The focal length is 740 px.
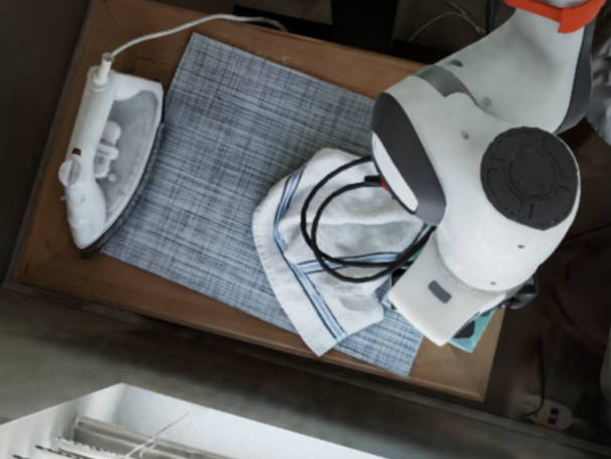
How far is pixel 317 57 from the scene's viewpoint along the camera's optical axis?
102.0 cm

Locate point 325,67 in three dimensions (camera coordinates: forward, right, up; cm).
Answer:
(101.8, 2.8, 22.2)

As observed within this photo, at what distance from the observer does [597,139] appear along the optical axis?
1.599 metres

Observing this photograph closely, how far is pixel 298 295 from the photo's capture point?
0.979 meters

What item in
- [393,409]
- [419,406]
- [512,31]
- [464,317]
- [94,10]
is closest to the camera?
[512,31]

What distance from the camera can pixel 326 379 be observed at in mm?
1502

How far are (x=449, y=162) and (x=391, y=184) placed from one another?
0.077m

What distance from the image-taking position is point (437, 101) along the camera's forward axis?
542mm

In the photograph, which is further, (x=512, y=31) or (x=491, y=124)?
(x=512, y=31)

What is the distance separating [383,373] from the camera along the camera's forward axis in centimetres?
97.6

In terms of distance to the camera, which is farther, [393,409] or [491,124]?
[393,409]

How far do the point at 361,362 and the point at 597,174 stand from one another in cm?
87.7

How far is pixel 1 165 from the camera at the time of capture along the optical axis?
1453 millimetres

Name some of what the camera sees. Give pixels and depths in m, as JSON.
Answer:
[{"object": "white iron", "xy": [94, 199], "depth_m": 0.937}]

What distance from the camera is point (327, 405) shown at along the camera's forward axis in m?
1.144

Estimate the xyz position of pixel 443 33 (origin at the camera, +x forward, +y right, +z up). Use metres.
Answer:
(1.641, 0.306, 0.432)

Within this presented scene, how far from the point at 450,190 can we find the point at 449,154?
0.027 m

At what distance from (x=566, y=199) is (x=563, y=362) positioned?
3.826 ft
